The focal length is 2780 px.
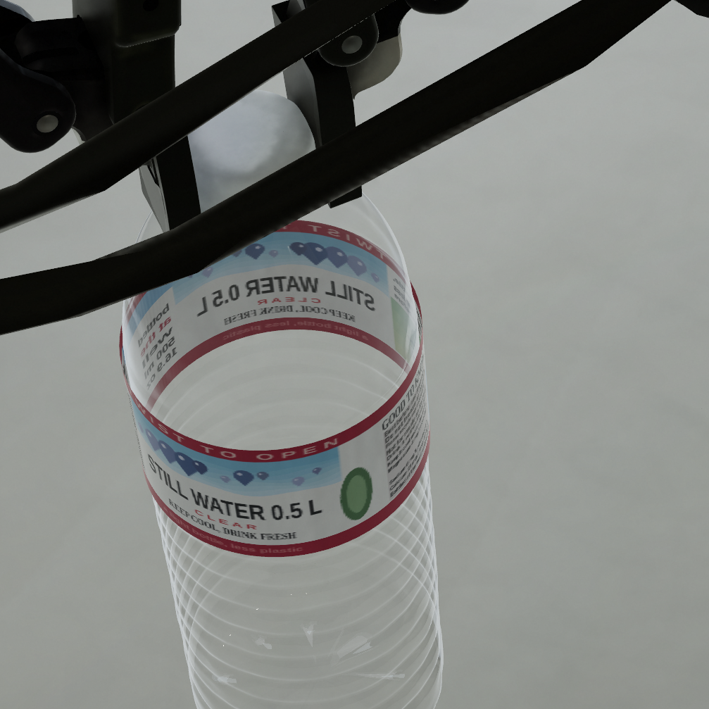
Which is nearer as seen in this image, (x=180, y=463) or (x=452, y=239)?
(x=180, y=463)

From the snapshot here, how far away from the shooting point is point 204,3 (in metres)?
0.891

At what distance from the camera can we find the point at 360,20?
0.786 feet

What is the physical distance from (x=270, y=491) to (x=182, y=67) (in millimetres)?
320

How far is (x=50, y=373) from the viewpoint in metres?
0.794

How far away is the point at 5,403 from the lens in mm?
788

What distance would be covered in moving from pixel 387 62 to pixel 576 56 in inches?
11.41

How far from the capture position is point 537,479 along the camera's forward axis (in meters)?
0.760

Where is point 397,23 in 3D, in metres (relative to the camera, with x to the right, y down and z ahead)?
(0.008, -0.062, 0.525)

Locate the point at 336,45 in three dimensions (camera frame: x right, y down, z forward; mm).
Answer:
(-3, -57, 515)

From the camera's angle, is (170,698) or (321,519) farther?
(170,698)

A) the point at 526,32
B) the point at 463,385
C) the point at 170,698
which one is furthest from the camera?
the point at 463,385

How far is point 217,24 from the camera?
885mm

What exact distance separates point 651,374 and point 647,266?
4.1 centimetres

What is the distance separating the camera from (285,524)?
0.587 m

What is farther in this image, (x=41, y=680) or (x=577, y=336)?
(x=577, y=336)

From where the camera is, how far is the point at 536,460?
0.764 meters

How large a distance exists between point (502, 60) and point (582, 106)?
2.011 ft

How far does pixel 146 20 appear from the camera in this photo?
488mm

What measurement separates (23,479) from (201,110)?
1.742 feet

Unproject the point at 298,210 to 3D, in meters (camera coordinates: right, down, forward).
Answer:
(-0.005, -0.013, 0.251)

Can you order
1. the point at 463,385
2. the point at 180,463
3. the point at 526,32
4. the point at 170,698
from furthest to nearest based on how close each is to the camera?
1. the point at 463,385
2. the point at 170,698
3. the point at 180,463
4. the point at 526,32

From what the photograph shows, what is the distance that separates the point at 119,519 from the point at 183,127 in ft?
1.695
